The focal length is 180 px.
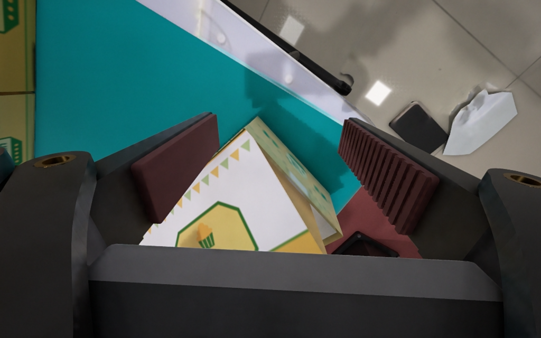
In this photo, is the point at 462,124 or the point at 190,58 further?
the point at 462,124

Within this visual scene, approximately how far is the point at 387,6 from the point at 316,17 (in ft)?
0.497

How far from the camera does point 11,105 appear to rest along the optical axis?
6.97 inches

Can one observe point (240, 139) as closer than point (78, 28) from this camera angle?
Yes

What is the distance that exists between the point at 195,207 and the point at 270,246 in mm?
67

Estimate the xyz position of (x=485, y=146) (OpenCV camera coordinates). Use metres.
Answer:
(0.602, -0.063, 0.517)

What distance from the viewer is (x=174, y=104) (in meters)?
0.185

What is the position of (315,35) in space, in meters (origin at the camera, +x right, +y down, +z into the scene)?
(0.105, -0.313, 0.433)

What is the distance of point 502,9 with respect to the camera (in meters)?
0.392

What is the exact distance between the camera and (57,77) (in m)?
0.181

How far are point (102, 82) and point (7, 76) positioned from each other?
7.2 cm

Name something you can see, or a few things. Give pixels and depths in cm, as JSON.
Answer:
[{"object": "phone", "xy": [407, 125], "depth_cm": 49.8}, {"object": "white wrapper", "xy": [472, 131], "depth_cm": 46.6}]

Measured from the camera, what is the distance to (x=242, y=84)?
0.173 metres

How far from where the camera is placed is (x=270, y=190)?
115 millimetres

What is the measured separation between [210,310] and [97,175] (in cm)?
4.2

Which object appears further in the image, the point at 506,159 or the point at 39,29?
the point at 506,159

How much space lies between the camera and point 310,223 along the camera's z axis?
0.128m

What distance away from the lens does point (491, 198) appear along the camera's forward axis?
3.4cm
